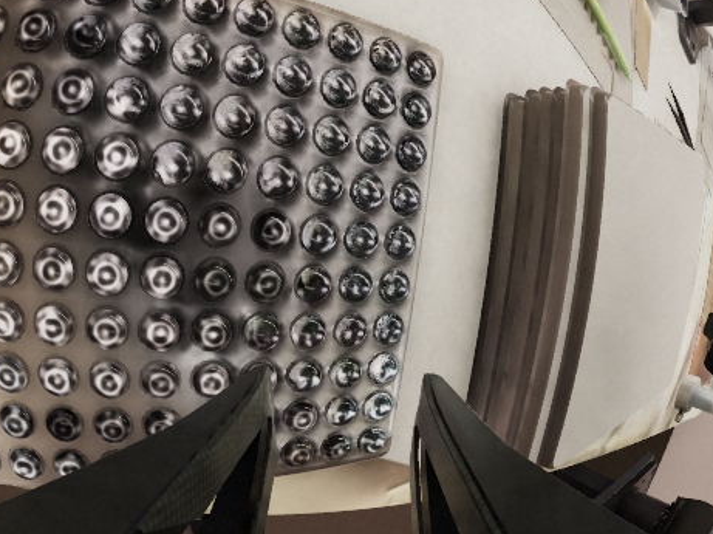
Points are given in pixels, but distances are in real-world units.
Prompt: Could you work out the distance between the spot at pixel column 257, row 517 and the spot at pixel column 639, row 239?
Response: 9.6 inches

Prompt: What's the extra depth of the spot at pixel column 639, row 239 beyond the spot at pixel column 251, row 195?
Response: 2.3 inches

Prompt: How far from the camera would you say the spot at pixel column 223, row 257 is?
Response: 6.1 inches

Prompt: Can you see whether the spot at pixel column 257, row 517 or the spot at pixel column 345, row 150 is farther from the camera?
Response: The spot at pixel column 345, row 150

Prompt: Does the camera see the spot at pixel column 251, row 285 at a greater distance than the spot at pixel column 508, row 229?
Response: No

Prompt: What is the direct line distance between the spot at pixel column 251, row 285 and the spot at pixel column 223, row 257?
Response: 0.6 inches

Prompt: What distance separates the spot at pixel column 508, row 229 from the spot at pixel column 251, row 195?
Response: 5.5 inches

